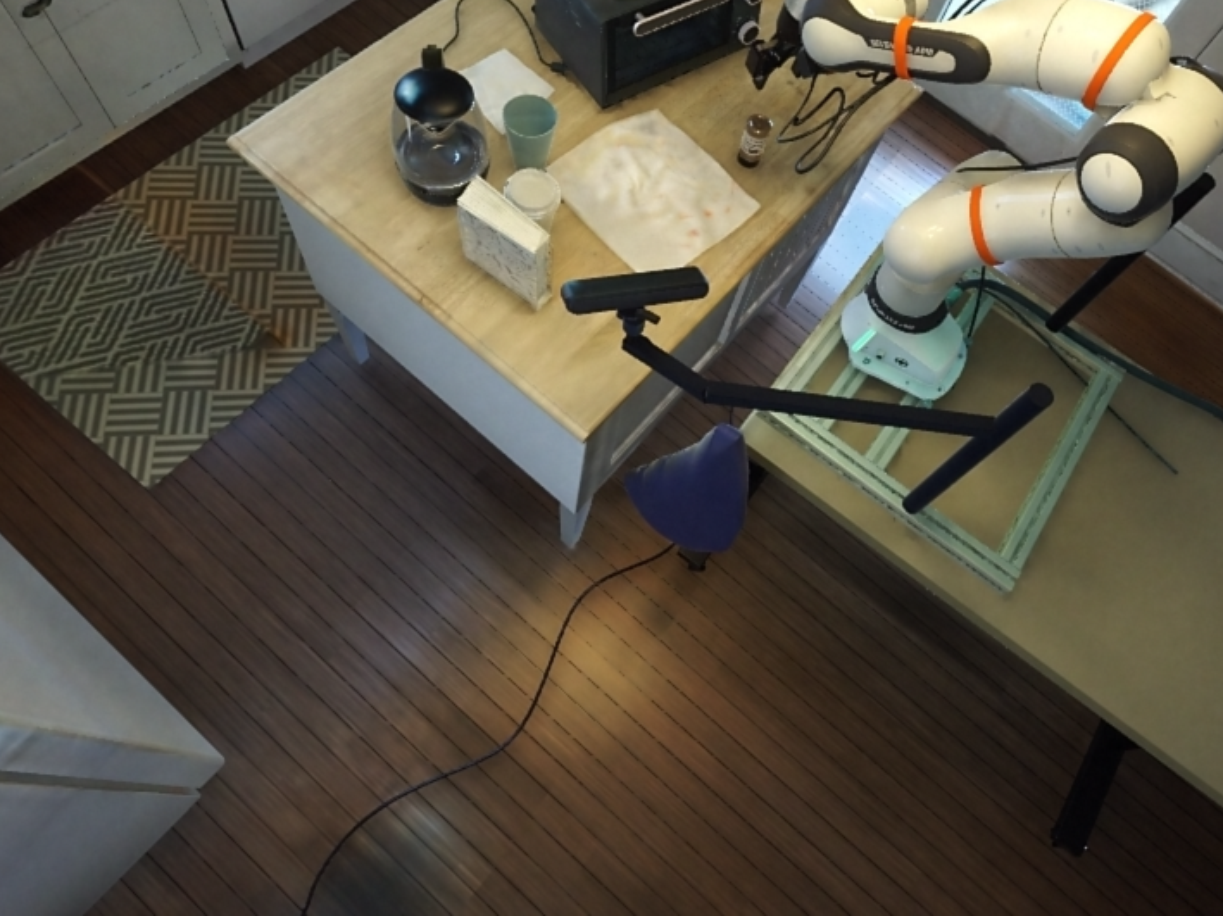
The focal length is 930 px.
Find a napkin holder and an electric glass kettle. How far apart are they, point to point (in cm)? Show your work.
Napkin holder: pixel (497, 261), depth ≈ 145.2 cm
Electric glass kettle: pixel (432, 121), depth ≈ 138.4 cm
Offset across the image ≈ 21.7 cm
Depth offset = 145.2 − 138.4 = 6.8 cm
Total distance = √(offset across the image² + depth offset²) = √(21.7² + 6.8²) = 22.7 cm
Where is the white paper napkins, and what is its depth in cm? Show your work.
Pixel: (526, 232)
Edges: (471, 181), (546, 270)
Size in pixels = √((546 − 471)² + (270 − 181)²) = 116 px
True size ≈ 17.2 cm
Distance = focal length × true size ÷ size in pixels = 930 × 17.2 ÷ 116 = 137.9 cm
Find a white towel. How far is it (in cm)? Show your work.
Pixel: (628, 187)
Edges: (593, 134), (706, 248)
Size in pixels = √((706 − 593)² + (248 − 134)²) = 161 px
True size ≈ 30.0 cm
Distance = focal length × true size ÷ size in pixels = 930 × 30.0 ÷ 161 = 173.3 cm
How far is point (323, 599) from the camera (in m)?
2.099
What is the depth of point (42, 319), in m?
2.257
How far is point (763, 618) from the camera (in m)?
2.251
